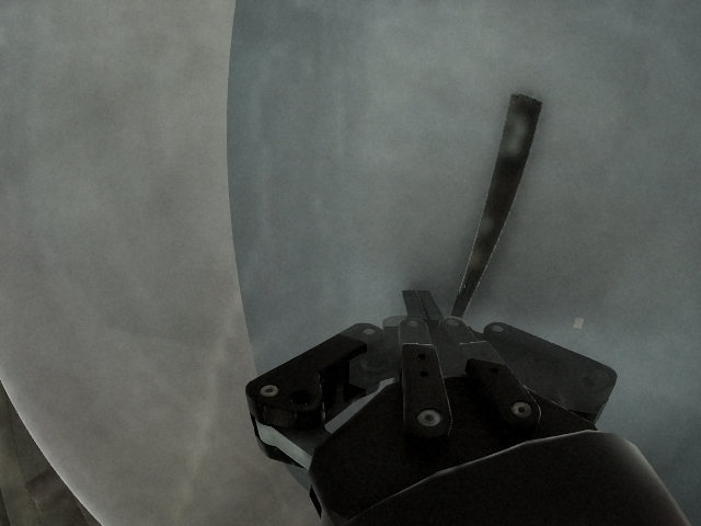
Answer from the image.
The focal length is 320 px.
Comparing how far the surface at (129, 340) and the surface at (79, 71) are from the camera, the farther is the surface at (129, 340).
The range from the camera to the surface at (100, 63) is 7 centimeters.
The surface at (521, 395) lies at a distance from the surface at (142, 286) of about 13 centimeters.
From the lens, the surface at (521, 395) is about 7 centimeters away.
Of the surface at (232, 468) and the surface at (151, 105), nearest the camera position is the surface at (151, 105).
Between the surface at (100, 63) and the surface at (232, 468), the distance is 19 centimeters.
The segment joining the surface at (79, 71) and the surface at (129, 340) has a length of 10 centimeters.
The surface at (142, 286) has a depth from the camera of 10 centimeters.
